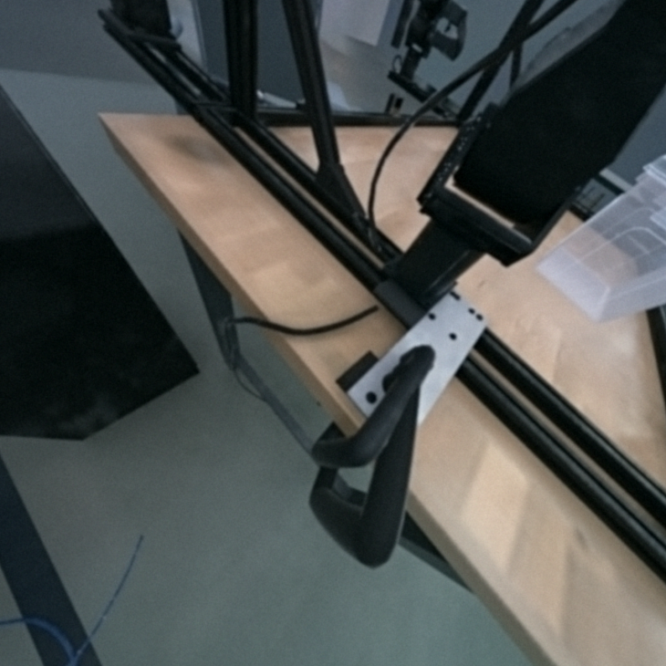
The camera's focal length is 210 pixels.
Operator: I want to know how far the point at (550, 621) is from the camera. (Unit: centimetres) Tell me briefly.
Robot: I'd estimate 13.8 cm.
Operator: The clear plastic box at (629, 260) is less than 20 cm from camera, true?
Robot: No.
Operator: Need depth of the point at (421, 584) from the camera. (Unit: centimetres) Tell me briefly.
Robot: Approximately 70.8 cm.
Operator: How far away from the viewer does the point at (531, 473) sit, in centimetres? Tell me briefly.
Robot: Approximately 18.9 cm.
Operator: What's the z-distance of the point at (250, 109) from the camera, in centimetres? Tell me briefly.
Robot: Its depth is about 30.3 cm.
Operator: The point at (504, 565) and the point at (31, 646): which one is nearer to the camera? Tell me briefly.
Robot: The point at (504, 565) is nearer.
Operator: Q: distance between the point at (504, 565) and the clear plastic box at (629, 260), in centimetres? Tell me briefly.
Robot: Close to 44.2 cm.
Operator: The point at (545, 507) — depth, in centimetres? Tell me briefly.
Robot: 17.7 cm.
